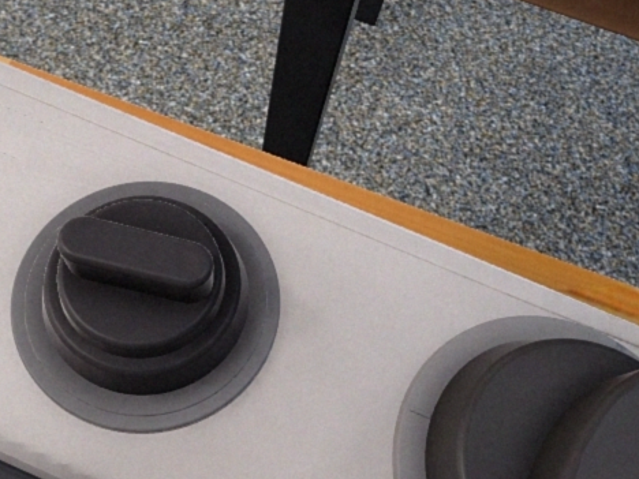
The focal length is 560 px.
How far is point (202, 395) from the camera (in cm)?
10.0
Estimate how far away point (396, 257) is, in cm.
11.5
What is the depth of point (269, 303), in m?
0.11
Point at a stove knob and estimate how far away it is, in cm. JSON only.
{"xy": [150, 330], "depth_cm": 9.0}
